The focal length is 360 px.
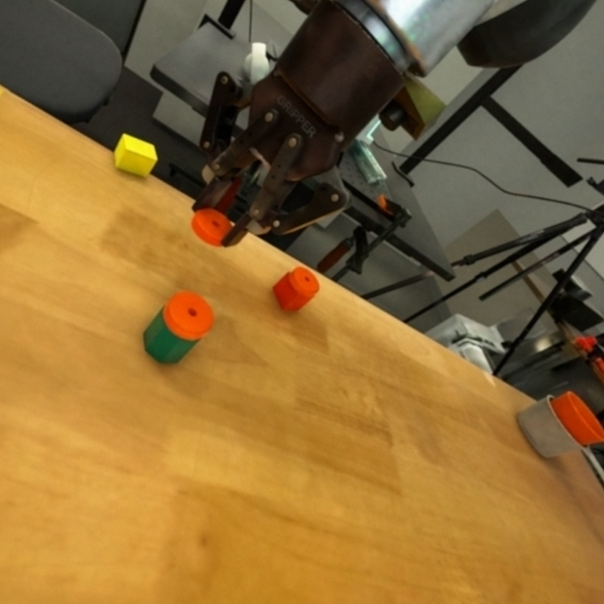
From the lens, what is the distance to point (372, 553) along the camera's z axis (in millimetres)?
312

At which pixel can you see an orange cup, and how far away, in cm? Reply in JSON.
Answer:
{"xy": [584, 424], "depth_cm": 59.5}

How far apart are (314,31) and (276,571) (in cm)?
34.0

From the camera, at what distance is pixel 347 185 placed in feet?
1.925

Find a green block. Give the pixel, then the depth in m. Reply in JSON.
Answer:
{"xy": [174, 348], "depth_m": 0.261}

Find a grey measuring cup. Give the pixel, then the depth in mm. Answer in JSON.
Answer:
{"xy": [537, 423], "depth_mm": 633}

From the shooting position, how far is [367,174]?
2.142 feet

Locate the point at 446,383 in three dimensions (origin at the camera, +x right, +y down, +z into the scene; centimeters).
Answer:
(21.5, 11.9, 57.6)

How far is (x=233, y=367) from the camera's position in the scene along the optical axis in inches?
12.60

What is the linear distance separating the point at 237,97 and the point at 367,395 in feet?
1.099

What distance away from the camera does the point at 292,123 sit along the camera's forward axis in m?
0.239

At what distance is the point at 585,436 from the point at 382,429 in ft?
1.291

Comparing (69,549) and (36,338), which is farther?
(36,338)

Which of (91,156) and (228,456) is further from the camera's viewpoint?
(91,156)

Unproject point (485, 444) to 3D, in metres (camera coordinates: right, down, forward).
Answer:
(0.252, 0.195, 0.544)

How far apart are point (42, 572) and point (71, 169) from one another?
31.5cm

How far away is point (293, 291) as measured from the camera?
398 millimetres

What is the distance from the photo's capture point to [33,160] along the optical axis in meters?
0.297

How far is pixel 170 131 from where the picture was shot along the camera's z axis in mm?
1855

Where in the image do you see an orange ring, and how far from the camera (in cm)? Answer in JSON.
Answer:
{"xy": [206, 225], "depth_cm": 28.3}

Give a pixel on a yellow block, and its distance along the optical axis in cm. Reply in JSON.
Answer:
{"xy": [142, 162], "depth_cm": 36.5}

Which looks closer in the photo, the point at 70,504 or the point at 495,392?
the point at 70,504
